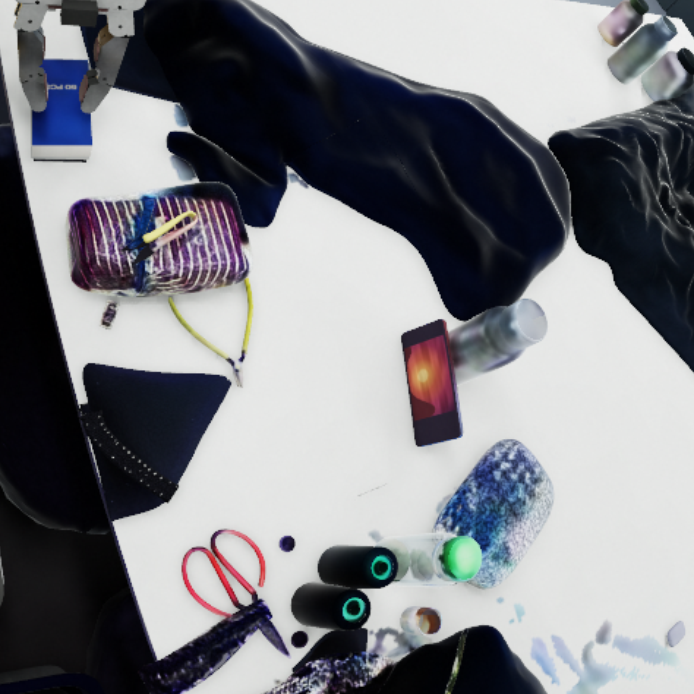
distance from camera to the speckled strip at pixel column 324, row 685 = 764 mm.
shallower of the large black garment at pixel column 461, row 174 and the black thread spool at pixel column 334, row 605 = The black thread spool.
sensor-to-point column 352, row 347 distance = 926 mm.
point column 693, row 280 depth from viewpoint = 1273 mm.
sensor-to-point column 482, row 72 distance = 1261 mm.
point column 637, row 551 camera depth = 1082 mm.
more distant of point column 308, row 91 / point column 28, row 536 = Point column 28, row 536.
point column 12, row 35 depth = 812 mm.
